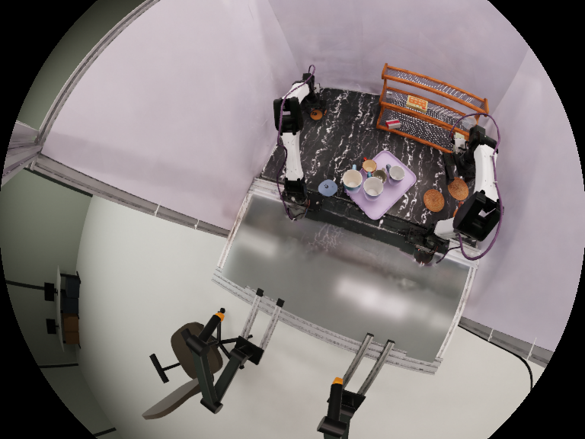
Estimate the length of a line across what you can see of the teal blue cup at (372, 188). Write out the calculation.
Physical size ≈ 9.9 cm
Edge pixels: (368, 200), (376, 177)
Size in pixels = √((376 - 368)² + (200 - 177)²) = 24 px
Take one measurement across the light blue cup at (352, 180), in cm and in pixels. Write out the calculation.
Physical size ≈ 9.8 cm
Edge pixels: (347, 170), (358, 191)
Size in pixels = √((358 - 347)² + (191 - 170)²) = 24 px
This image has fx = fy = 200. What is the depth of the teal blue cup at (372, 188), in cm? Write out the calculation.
Depth = focal length · physical size / size in pixels = 200 · 9.9 / 24 = 82.5 cm
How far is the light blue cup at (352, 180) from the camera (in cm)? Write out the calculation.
Depth = focal length · physical size / size in pixels = 200 · 9.8 / 24 = 81.7 cm
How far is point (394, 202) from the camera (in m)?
0.80
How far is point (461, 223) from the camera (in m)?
0.37
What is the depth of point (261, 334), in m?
1.59
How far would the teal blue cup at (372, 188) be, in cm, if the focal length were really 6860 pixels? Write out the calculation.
Depth = focal length · physical size / size in pixels = 6860 · 9.9 / 24 = 2829.8 cm
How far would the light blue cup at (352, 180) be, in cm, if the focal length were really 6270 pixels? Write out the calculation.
Depth = focal length · physical size / size in pixels = 6270 · 9.8 / 24 = 2560.3 cm
